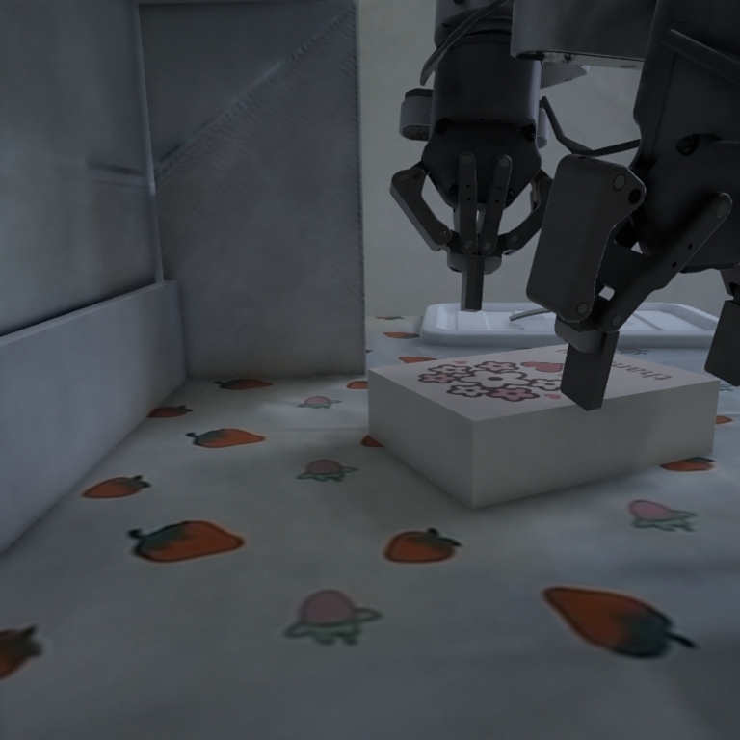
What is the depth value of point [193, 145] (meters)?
0.531m

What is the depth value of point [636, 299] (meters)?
0.261m

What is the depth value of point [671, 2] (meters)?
0.237m

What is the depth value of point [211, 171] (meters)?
0.536m

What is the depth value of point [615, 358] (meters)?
0.425m

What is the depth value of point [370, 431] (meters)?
0.418m

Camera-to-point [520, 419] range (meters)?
0.317m

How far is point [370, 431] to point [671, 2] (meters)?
0.272m

